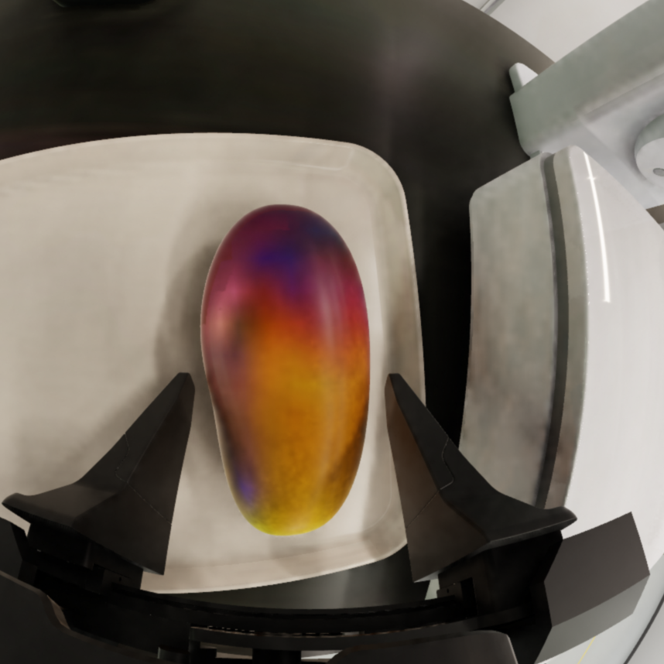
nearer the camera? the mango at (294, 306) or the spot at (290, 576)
The mango at (294, 306).

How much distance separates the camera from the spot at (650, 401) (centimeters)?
13.7 cm.

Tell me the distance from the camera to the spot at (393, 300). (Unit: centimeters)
18.0 cm.

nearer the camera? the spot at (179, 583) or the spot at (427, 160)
The spot at (179, 583).

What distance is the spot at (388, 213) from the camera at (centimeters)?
18.0 cm.

